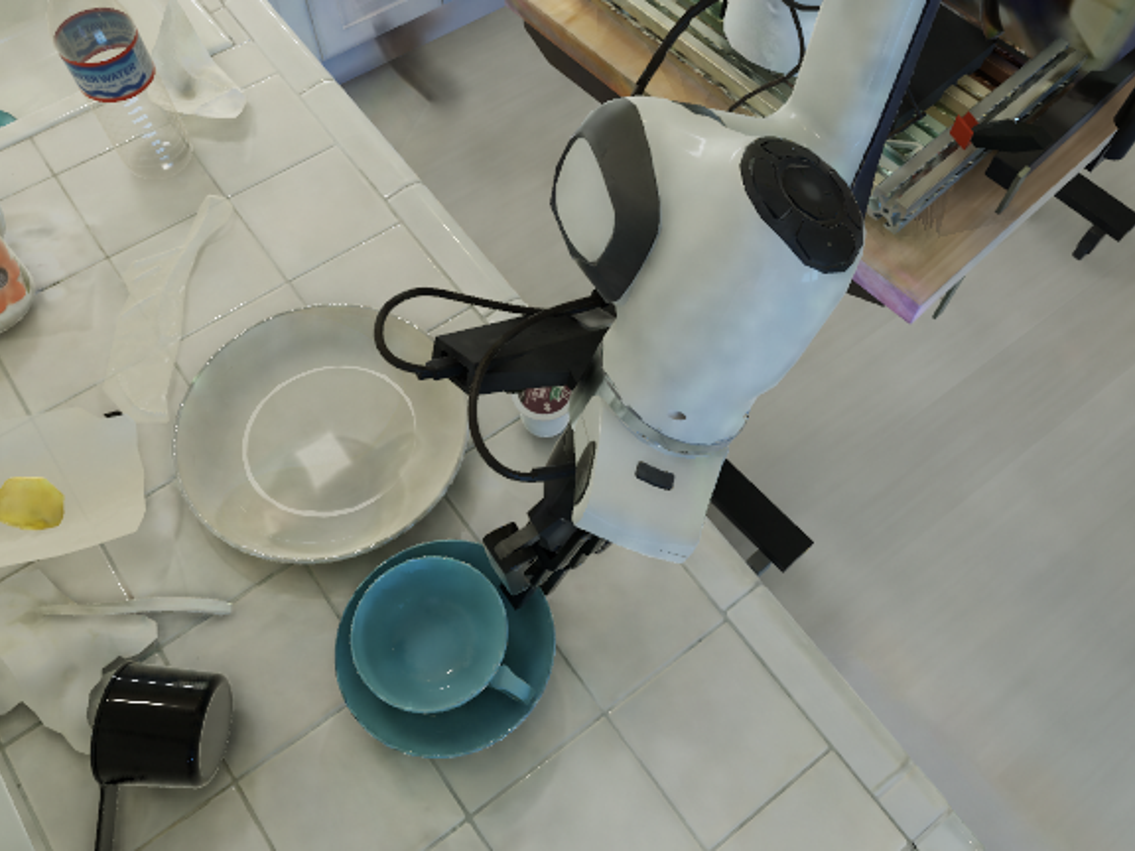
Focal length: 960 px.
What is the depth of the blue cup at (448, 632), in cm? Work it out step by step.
Actual size ≈ 10.2 cm
Opposite edges: (351, 641), (508, 627)
Apparent size = √((508 - 351)² + (641 - 627)²) = 158 px
Distance from the camera = focal length · actual size / apparent size = 960 · 10.2 / 158 = 62.0 cm
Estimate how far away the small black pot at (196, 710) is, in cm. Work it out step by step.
Actual size ≈ 7.8 cm
Opposite edges: (90, 751), (218, 770)
Apparent size = √((218 - 90)² + (770 - 751)²) = 129 px
Distance from the camera = focal length · actual size / apparent size = 960 · 7.8 / 129 = 58.0 cm
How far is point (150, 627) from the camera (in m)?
0.668
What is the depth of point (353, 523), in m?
0.711
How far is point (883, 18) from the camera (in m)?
0.476
